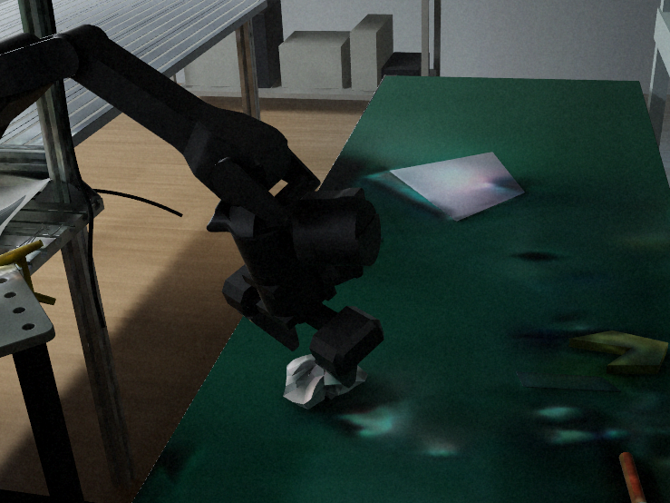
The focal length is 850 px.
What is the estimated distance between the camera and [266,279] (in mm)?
772

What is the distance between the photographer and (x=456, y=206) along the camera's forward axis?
129.1 centimetres

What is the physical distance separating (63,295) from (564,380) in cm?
196.9

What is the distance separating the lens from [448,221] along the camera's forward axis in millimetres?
1253

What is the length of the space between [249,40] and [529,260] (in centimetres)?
145.8

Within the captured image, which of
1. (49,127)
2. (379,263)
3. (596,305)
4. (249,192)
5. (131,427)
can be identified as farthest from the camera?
(131,427)

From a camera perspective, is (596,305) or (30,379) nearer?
(596,305)

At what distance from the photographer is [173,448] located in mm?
836

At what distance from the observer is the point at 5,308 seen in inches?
39.80

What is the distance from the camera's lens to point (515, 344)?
966 mm

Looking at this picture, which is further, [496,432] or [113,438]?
[113,438]

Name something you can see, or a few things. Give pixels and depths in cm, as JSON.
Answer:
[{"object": "slim stick", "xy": [633, 474], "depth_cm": 75.7}, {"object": "sheet", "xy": [461, 183], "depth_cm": 136.5}, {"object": "yellow angular block", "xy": [639, 362], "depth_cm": 90.5}, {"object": "yellow clamp", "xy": [24, 251], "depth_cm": 110.6}]

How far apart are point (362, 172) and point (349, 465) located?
71.1cm

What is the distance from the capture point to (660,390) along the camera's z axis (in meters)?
0.881

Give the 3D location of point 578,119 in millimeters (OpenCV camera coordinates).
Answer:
(465, -251, 1613)

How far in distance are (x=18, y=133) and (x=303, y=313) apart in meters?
0.852

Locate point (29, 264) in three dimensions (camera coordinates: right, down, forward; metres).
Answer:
(-0.419, 0.018, 1.162)

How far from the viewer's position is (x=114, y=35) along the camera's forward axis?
6.716 ft
